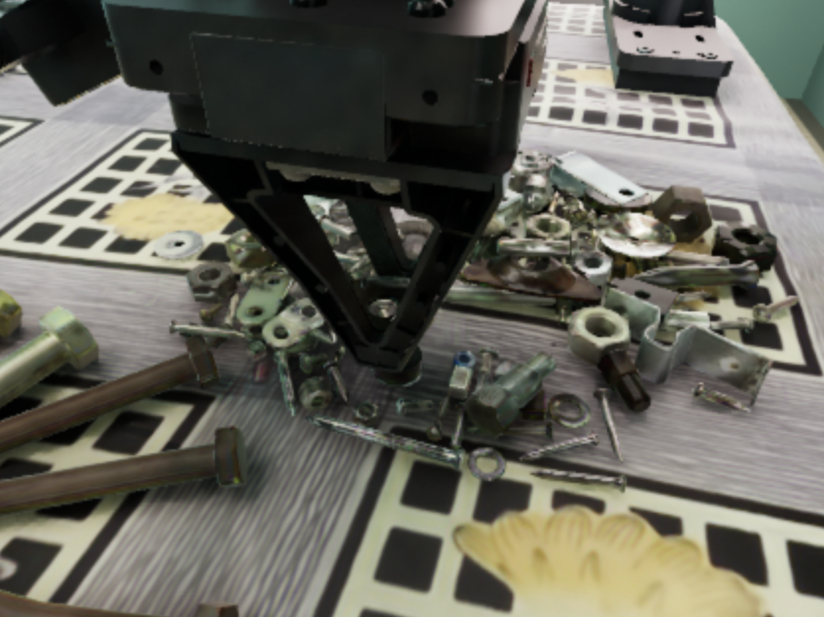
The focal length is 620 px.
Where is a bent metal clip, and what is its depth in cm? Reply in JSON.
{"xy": [714, 357], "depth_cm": 20.3}
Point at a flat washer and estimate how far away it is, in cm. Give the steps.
Position in the image: (194, 247)
Endpoints: (154, 245), (202, 245)
Size in pixels = 202 - 154 = 48 px
Physical size ≈ 2.0 cm
Depth = focal length * physical size / size in pixels = 620 * 2.0 / 48 = 25.8 cm
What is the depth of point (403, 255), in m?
0.196
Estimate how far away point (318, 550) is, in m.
0.158
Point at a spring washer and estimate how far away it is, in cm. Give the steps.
Position in the image: (584, 416)
Endpoints: (548, 410), (588, 410)
Size in pixels = 588 - 548 = 40 px
Physical size ≈ 1.3 cm
Depth = focal length * physical size / size in pixels = 620 * 1.3 / 40 = 20.1 cm
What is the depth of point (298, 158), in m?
0.117
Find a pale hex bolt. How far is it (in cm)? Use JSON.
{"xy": [38, 361], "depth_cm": 19.1}
